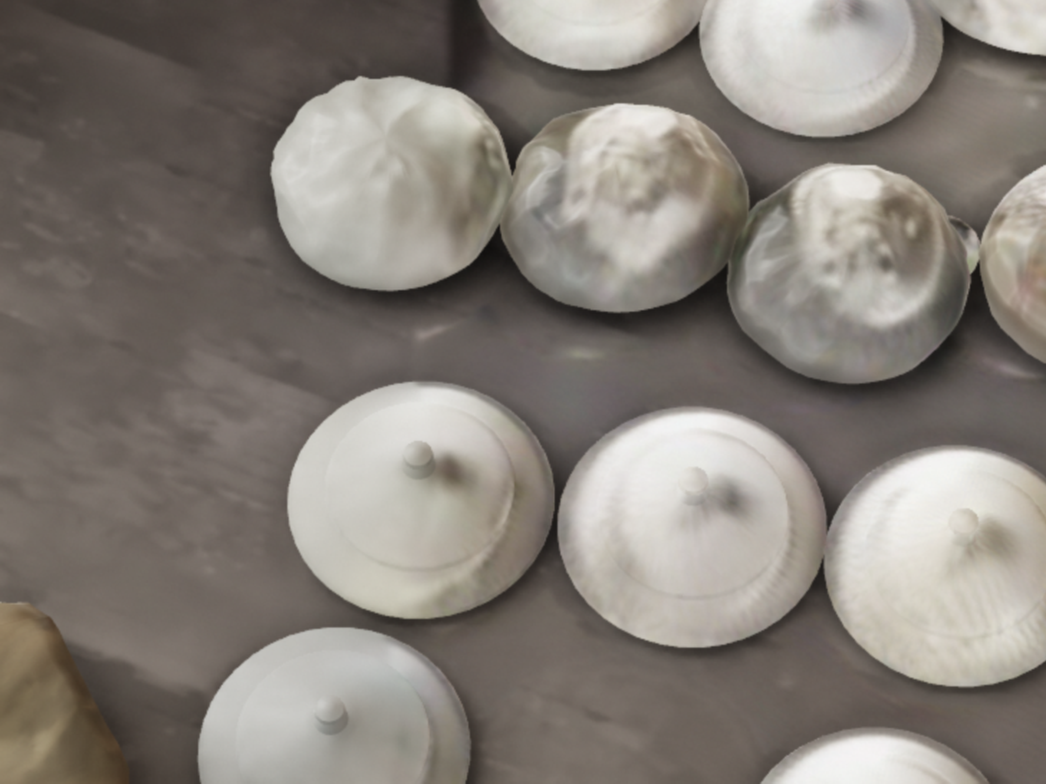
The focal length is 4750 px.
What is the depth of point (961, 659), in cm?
53.5
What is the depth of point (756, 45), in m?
0.578
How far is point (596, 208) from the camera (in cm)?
55.5
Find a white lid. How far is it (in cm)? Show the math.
Location: (831, 28)
Endpoints: (700, 34), (942, 34)
Apparent span = 942 - 700 = 242 px
True span ≈ 3.0 cm
Depth = focal length × true span / apparent span = 4750 × 3.0 / 242 = 58.9 cm
